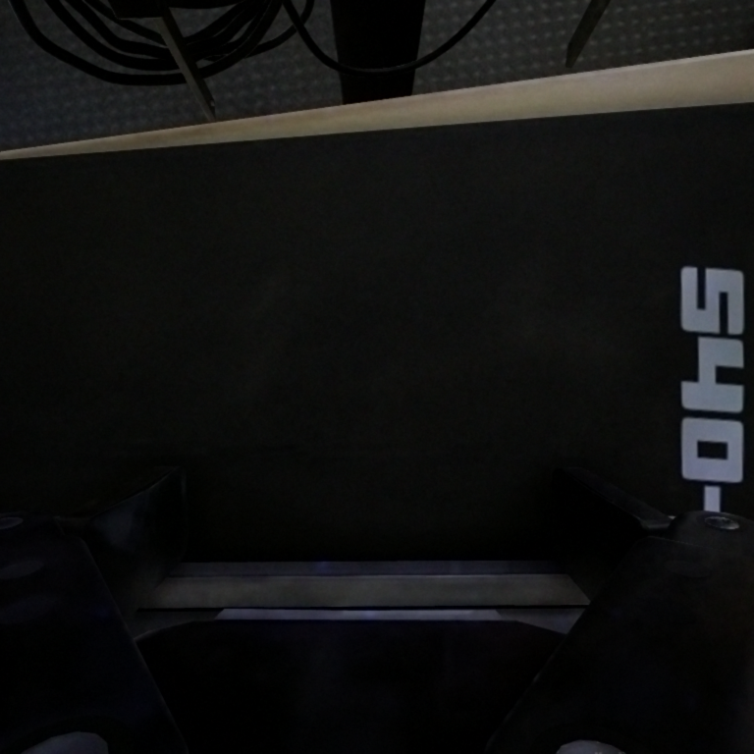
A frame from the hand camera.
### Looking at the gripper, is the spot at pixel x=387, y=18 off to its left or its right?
Right.

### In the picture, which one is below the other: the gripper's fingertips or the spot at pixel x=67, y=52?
The gripper's fingertips.

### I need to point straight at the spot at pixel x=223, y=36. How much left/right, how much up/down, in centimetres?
Left: 10.3 cm / up: 25.1 cm.

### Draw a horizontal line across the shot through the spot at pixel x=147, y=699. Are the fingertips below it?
No.

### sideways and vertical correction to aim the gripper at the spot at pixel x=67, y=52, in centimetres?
Left: 17.5 cm / up: 20.7 cm.

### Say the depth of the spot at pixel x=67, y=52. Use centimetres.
Approximately 26.3 cm.

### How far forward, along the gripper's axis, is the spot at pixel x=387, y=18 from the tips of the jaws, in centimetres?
Approximately 30.1 cm.

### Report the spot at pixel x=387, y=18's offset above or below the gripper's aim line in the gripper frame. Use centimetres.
Up: 33.0 cm.

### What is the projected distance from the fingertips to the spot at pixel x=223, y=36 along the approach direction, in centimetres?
Approximately 20.5 cm.

